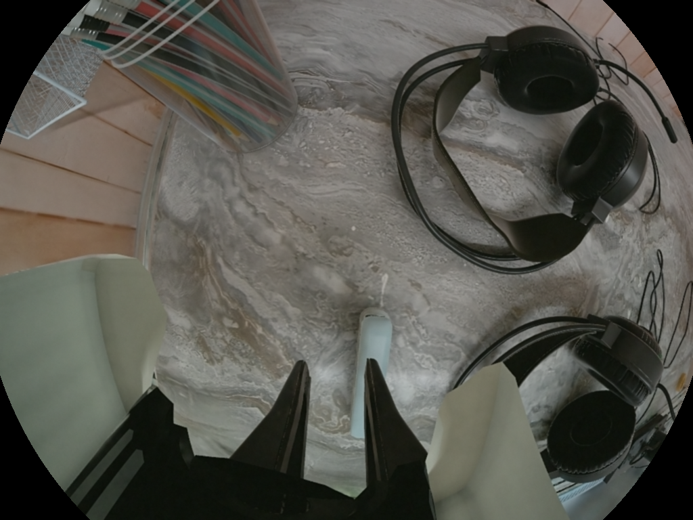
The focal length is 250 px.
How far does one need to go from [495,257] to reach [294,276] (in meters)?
0.16

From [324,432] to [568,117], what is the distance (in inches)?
16.25

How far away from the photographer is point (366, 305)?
186 millimetres

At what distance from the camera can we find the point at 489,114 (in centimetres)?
17.8

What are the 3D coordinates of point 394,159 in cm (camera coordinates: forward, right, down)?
(18.5, 3.8, -7.9)

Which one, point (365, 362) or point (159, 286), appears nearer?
point (365, 362)

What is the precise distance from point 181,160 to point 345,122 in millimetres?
162

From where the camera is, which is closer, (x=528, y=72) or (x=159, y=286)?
(x=528, y=72)

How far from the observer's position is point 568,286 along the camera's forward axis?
6.80 inches

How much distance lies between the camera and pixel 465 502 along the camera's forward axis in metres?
0.01

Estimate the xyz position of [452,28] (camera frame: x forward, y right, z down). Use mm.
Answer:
(178, 119, -260)

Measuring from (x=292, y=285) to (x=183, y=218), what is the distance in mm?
123

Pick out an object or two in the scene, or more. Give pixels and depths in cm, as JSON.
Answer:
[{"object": "clear pencil jar", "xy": [216, 75], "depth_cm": 9.5}, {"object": "black headphones", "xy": [602, 339], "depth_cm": 11.3}]

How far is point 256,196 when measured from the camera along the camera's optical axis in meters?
0.19

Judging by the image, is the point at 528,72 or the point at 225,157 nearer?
the point at 528,72

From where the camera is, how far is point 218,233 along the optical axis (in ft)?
0.64

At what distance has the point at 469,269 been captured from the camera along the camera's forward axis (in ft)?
0.59

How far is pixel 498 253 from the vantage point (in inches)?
7.05
